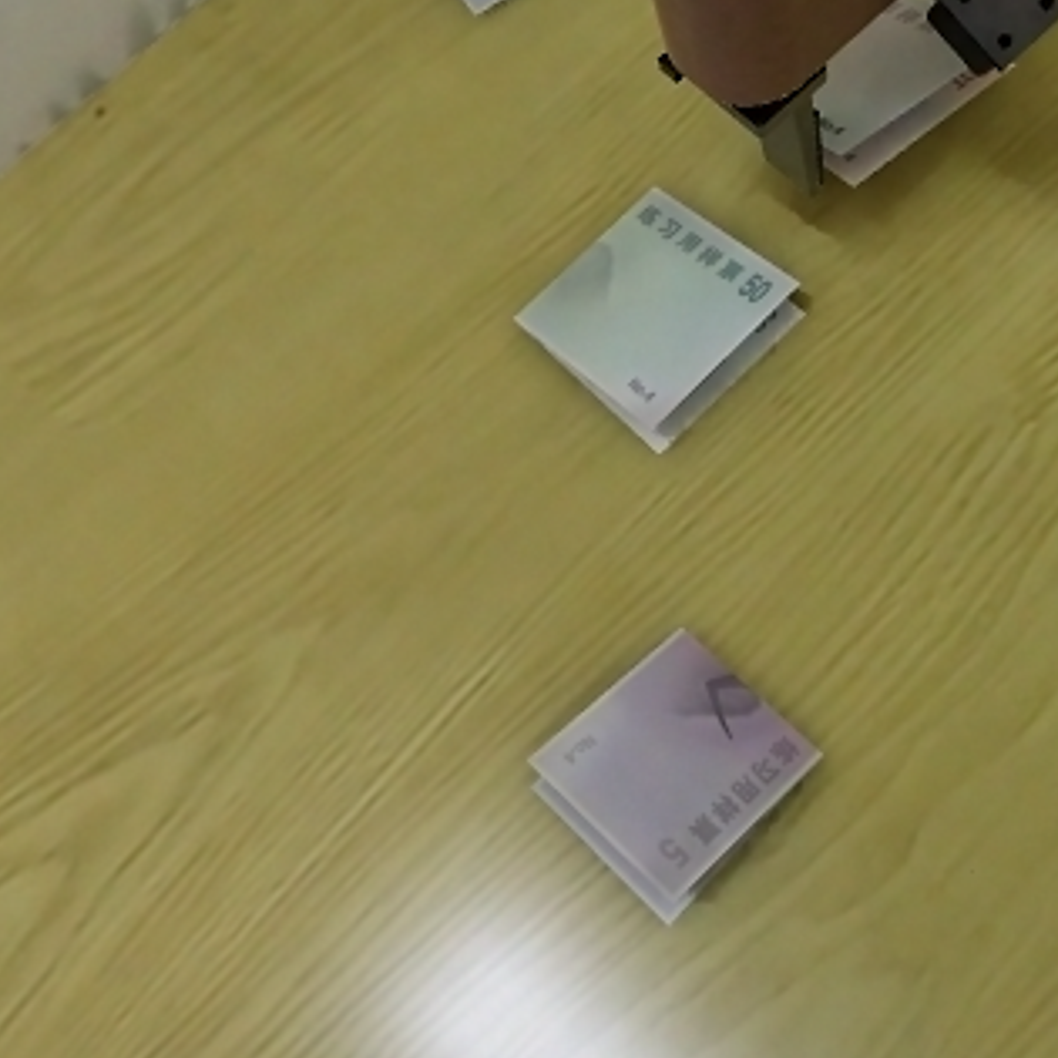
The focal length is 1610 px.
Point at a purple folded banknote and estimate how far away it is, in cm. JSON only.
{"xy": [670, 757], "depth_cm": 46.9}
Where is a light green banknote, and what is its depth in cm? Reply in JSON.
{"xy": [606, 317], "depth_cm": 53.3}
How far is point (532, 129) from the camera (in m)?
0.576
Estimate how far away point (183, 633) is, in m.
0.523
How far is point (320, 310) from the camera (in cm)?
56.1
